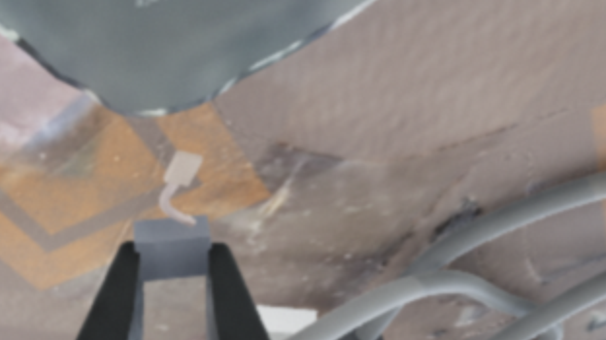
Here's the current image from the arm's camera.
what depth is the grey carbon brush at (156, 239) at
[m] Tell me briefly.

Looking through the camera, the grey carbon brush at (156, 239) is about 0.099 meters away.

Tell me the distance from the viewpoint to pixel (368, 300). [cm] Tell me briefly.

Pixel (368, 300) is at a depth of 23.6 centimeters.

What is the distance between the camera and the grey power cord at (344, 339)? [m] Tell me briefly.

The grey power cord at (344, 339) lies at roughly 0.294 meters from the camera.

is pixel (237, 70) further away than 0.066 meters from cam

yes

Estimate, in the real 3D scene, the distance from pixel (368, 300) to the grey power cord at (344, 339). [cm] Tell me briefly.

Taking depth into account, pixel (368, 300) and the grey power cord at (344, 339) are 6.5 centimeters apart.

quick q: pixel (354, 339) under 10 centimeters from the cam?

no

